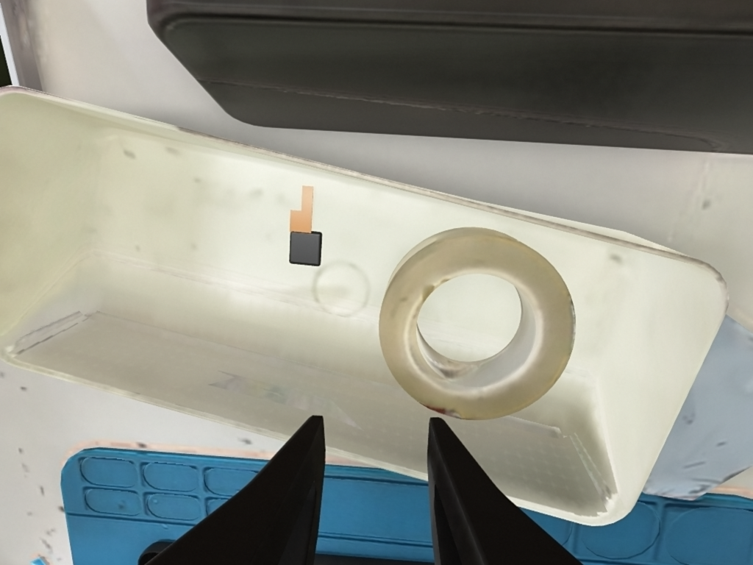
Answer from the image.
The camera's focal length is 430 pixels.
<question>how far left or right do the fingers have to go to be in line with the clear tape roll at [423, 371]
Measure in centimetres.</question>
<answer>1.5 centimeters right</answer>
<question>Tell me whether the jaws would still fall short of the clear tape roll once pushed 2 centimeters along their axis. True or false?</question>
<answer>true</answer>
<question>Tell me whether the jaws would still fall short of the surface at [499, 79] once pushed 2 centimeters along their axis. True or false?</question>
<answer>true</answer>
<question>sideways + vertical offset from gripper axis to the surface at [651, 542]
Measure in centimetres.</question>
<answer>11.2 centimeters right, 9.1 centimeters down</answer>
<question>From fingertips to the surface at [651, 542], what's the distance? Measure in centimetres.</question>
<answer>14.9 centimeters</answer>
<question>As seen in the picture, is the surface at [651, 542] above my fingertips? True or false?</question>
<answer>false</answer>
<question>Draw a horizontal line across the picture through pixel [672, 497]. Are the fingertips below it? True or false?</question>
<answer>false</answer>
